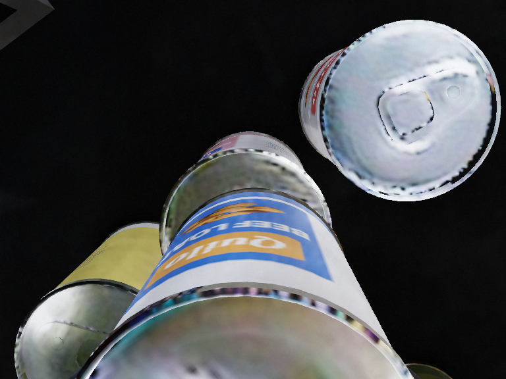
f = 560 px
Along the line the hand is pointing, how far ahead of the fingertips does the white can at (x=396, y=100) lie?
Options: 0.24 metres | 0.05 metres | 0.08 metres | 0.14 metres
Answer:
0.08 metres
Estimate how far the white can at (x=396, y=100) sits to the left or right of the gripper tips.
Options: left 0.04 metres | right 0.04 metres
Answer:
right 0.04 metres
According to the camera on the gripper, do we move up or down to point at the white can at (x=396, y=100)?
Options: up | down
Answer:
up
